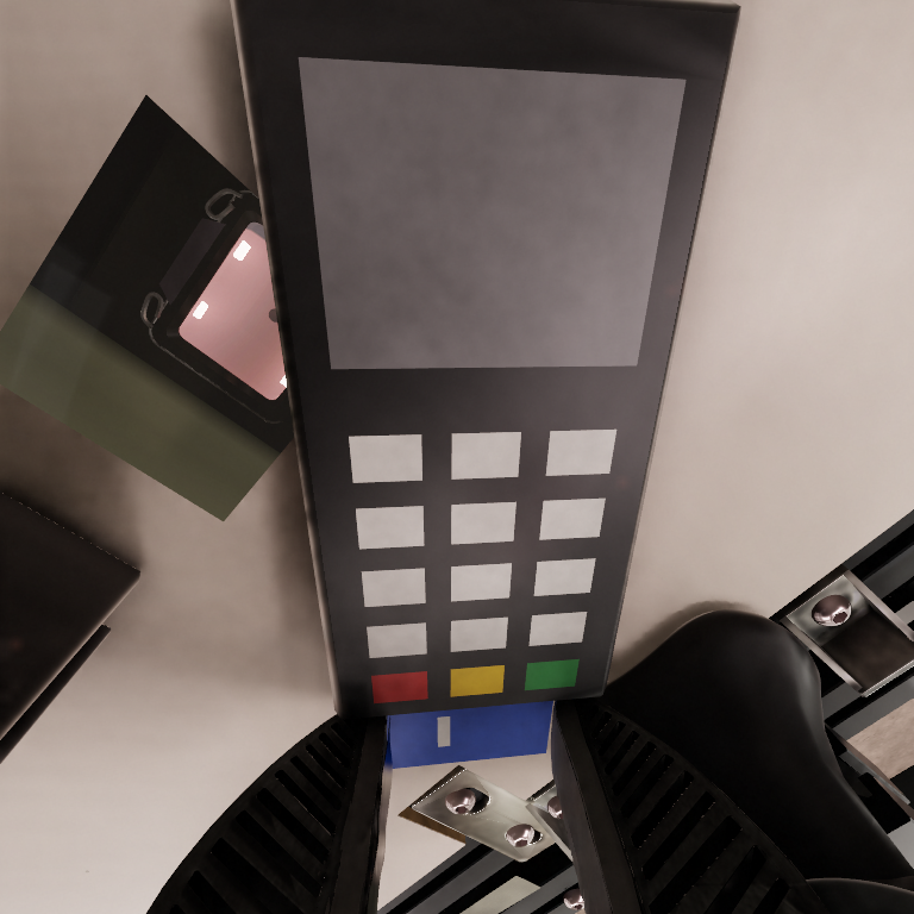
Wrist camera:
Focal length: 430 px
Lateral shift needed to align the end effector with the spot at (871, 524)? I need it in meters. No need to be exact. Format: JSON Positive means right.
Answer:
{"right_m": 0.13}
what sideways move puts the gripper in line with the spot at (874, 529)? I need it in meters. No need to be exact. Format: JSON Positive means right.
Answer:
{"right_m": 0.13}
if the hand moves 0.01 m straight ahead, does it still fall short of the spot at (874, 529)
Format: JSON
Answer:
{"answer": true}
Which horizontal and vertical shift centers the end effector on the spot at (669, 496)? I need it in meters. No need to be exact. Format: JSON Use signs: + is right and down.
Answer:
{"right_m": 0.06, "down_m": -0.07}
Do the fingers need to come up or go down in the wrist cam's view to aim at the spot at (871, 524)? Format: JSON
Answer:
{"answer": "up"}
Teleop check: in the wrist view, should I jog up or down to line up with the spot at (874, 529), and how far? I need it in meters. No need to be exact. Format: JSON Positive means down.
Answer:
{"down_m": -0.05}
